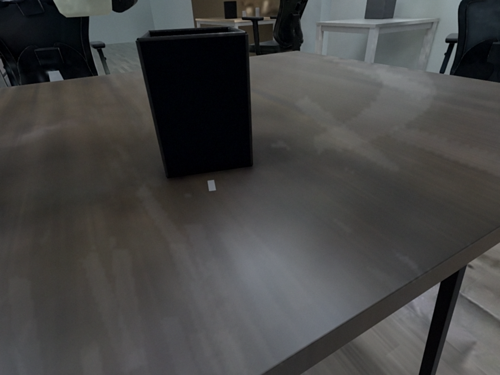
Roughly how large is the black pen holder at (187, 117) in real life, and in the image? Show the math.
Real size ~ 14.6 cm
Opposite edges: (190, 28), (210, 172)
Size in pixels = sqrt((210 - 190)**2 + (172 - 28)**2) = 145 px
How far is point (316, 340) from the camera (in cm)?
14.1
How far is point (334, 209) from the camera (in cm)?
22.9
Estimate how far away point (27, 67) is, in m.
1.575
